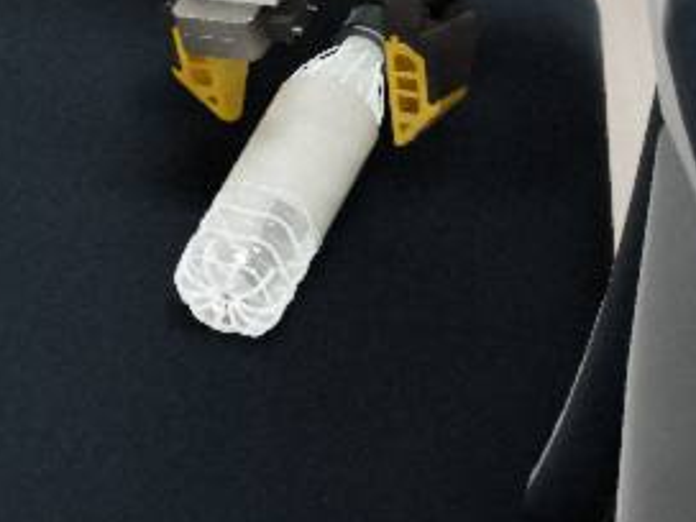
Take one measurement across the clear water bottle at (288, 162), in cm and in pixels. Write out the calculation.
Real size ≈ 5.3 cm
Endpoints: (250, 140), (345, 196)
Size in the image = √((345 − 250)² + (196 − 140)²) = 110 px
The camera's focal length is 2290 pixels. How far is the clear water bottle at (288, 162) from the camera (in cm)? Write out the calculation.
Distance = focal length × real size / size in the image = 2290 × 5.3 / 110 = 110.3 cm
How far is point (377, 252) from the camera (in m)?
1.113
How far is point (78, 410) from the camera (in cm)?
106.0
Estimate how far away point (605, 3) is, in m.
1.891
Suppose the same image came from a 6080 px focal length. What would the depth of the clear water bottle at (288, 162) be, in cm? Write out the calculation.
Distance = focal length × real size / size in the image = 6080 × 5.3 / 110 = 292.9 cm
